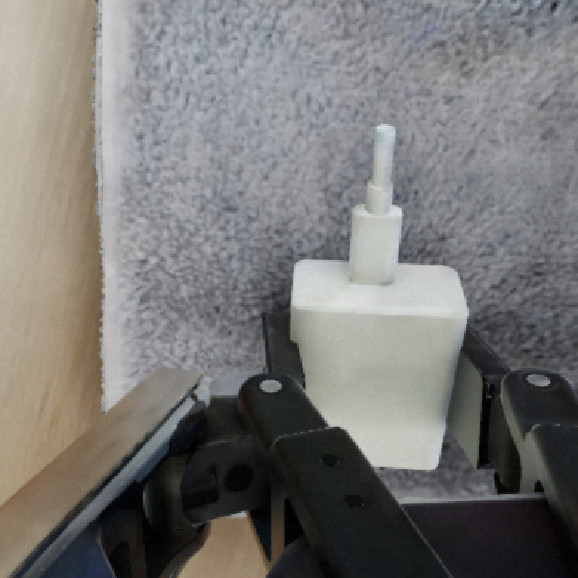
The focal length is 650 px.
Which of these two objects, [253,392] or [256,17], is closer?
[253,392]

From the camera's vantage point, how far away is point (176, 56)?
0.506ft

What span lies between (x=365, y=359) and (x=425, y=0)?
0.09 m

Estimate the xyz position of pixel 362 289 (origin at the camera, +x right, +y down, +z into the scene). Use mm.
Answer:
(16, 0, 147)

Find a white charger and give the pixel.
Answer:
[402,385]

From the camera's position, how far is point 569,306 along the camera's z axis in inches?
7.38

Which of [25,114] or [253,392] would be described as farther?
[25,114]

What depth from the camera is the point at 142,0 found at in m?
0.15

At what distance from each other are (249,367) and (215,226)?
0.04 m

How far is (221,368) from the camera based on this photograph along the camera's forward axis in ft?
0.61

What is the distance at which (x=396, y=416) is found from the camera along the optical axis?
0.16 meters

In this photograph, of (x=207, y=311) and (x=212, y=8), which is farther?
(x=207, y=311)

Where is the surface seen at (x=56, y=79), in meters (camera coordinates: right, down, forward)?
(-0.064, -0.058, 0.173)

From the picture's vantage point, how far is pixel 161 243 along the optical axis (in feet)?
0.54

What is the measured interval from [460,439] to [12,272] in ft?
0.42

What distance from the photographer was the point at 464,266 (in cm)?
18.1

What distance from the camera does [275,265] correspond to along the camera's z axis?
0.563ft
